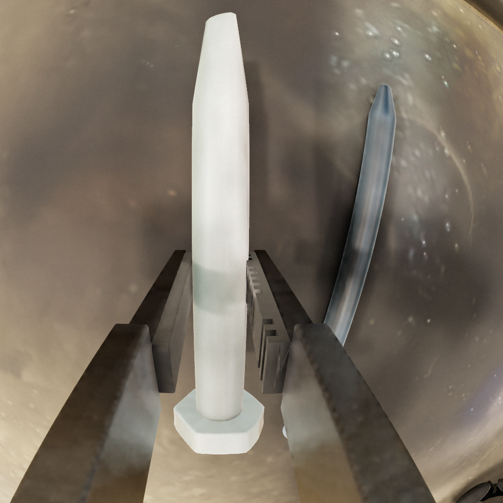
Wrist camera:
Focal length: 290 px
To line the gripper up with the blue-grey metal rod at (378, 124), it needs to move 0.08 m right.
The fingertips would come level with the blue-grey metal rod at (378, 124) after a forward move of 0.04 m.
